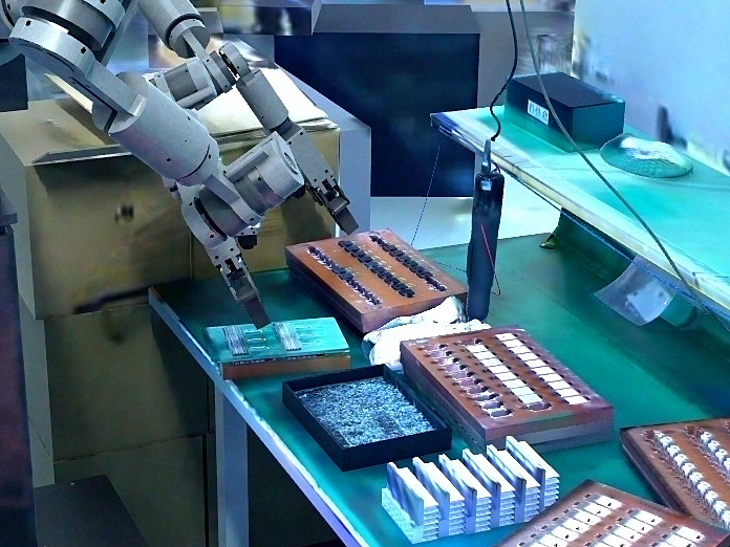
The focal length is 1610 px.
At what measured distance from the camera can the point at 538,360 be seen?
2.229 m

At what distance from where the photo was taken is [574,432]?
2.093m

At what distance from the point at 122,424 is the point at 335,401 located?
0.660 metres

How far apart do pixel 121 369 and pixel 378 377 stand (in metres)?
0.604

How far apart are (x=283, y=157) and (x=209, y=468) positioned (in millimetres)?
1067

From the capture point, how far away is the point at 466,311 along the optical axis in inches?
95.48

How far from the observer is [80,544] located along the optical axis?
2.464 m

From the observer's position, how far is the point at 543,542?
1788 millimetres

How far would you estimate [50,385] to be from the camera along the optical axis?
2.644 meters

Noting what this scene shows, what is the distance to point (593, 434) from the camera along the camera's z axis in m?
2.108

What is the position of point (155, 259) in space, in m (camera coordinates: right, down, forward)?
(-0.345, -0.023, 2.646)

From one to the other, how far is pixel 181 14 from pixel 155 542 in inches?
37.43

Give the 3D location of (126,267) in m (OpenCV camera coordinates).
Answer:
(-0.391, -0.009, 2.631)

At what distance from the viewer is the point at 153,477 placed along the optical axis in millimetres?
2781

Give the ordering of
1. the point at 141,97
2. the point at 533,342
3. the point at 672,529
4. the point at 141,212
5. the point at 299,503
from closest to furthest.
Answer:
the point at 141,97 < the point at 672,529 < the point at 533,342 < the point at 141,212 < the point at 299,503

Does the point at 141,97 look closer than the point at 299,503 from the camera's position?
Yes

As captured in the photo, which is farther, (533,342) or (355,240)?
(355,240)

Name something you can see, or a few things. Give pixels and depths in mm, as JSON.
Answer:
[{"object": "brown pad tray", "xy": [469, 381], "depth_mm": 2172}, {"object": "black tray", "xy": [398, 450], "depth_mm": 2062}, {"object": "brown transistor tray", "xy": [362, 289], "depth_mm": 2468}, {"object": "green board", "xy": [329, 334], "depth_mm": 2348}]
